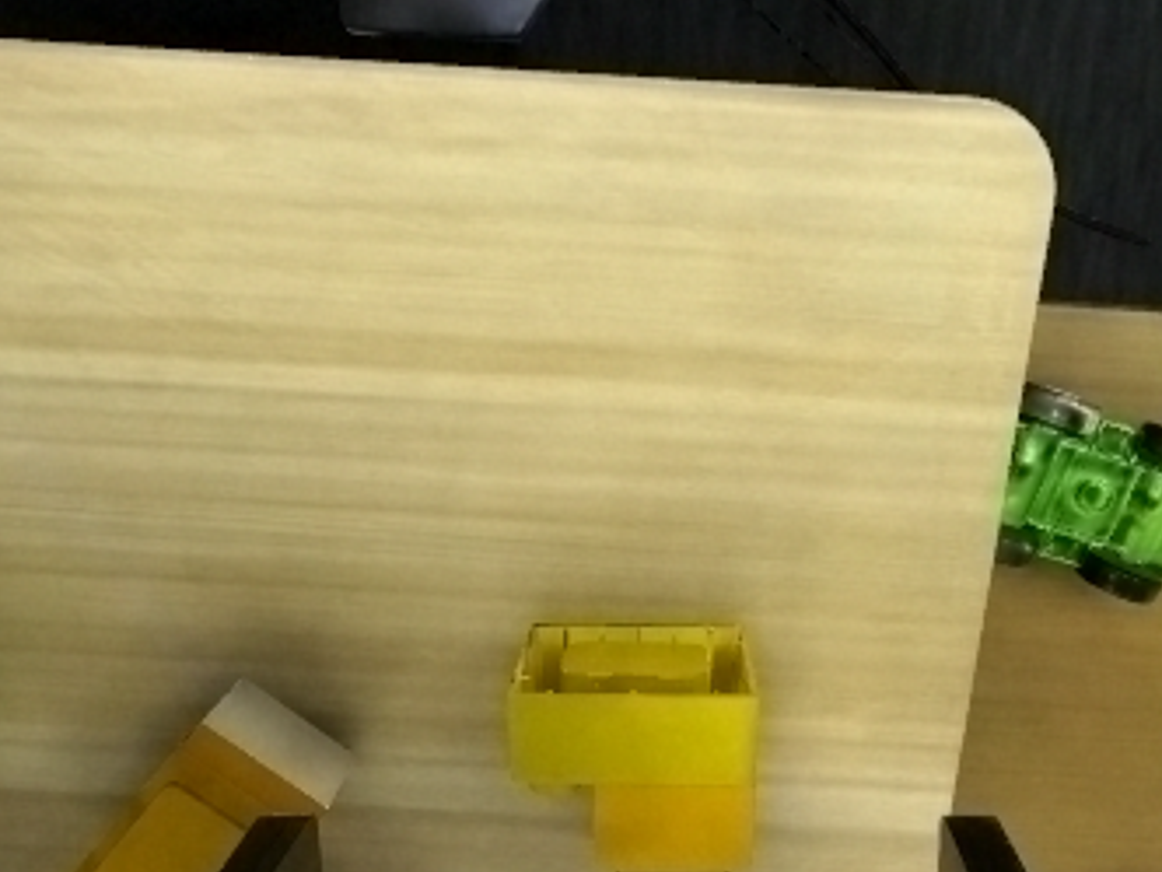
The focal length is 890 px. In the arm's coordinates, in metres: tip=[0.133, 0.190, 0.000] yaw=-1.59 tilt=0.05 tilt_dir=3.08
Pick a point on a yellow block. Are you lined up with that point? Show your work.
Yellow block: at (677, 681)
Where the gripper would land: (638, 703)
Error right in the image ≈ 0.007 m
Error up in the image ≈ 0.000 m
Image right, in the arm's axes = (cos(yaw), sin(yaw)) = (cos(-1.59), sin(-1.59)) = (-0.019, -1.000)
Image up, in the arm's axes = (-sin(yaw), cos(yaw)) = (1.000, -0.019)
Move = error right * image right + error up * image up = 0.007 * (-0.019, -1.000) + 0.000 * (1.000, -0.019) = (0.000, -0.007) m
New position = tip + move = (0.133, 0.190) + (0.000, -0.007) = (0.133, 0.183) m
Distance to move = sqrt(0.000^2 + (-0.007)^2) = 0.007 m
Lined up (within 0.02 m)? 0.007 < 0.02, so yes
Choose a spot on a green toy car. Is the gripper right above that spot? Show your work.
Green toy car: at (1128, 548)
Where the gripper would land: (638, 703)
Error right in the image ≈ 0.167 m
Error up in the image ≈ -0.023 m (as if seen from straight overhead; perspective puts the point's pixel above the landing spot)
Image right, in the arm's axes = (cos(yaw), sin(yaw)) = (cos(-1.59), sin(-1.59)) = (-0.019, -1.000)
Image up, in the arm's axes = (-sin(yaw), cos(yaw)) = (1.000, -0.019)
Move = error right * image right + error up * image up = 0.167 * (-0.019, -1.000) + (-0.023) * (1.000, -0.019) = (-0.026, -0.167) m
New position = tip + move = (0.133, 0.190) + (-0.026, -0.167) = (0.107, 0.023) m
Distance to move = sqrt((-0.026)^2 + (-0.167)^2) = 0.169 m
Lined up (within 0.02 m)? 0.169 >= 0.02, so no
